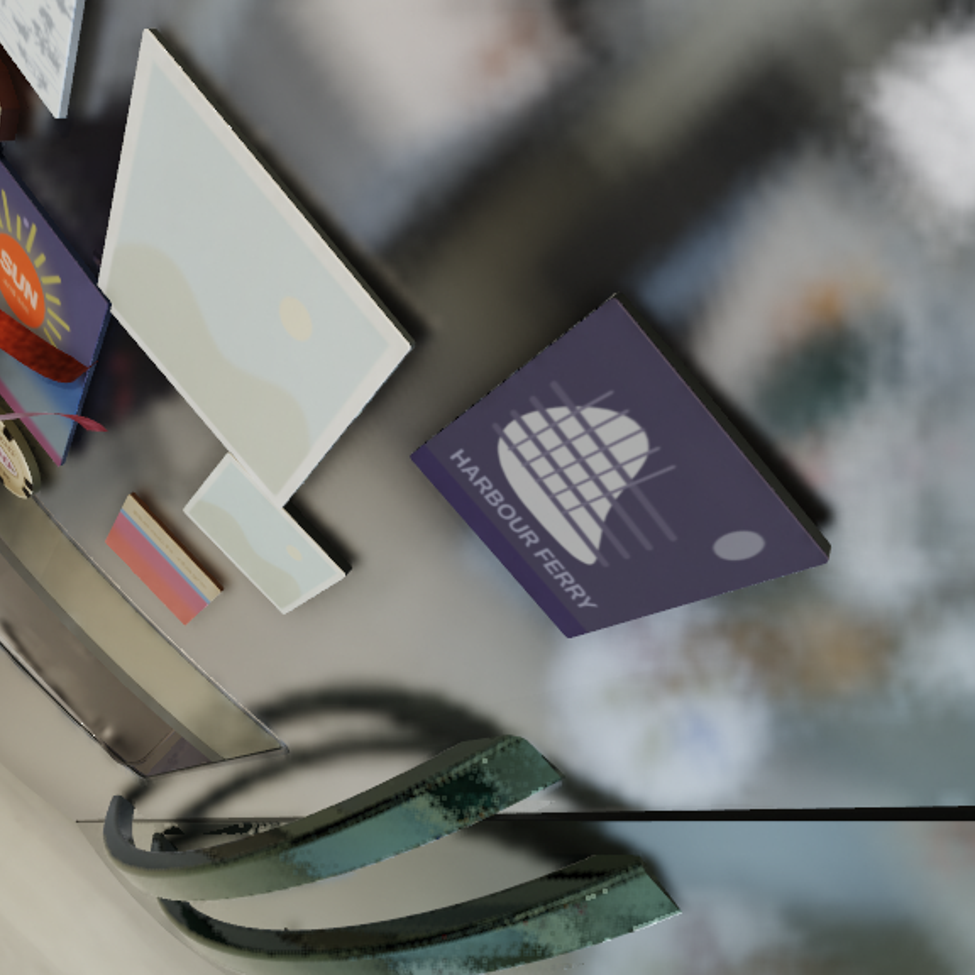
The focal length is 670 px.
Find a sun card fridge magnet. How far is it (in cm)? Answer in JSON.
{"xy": [29, 302], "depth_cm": 25.7}
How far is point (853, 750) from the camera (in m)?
0.181
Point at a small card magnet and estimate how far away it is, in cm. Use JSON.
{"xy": [278, 544], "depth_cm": 24.8}
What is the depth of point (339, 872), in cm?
32.5
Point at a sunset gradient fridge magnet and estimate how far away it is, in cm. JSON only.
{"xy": [163, 564], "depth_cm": 32.0}
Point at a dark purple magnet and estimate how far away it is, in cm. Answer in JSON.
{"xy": [588, 432], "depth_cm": 15.0}
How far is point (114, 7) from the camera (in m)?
0.163
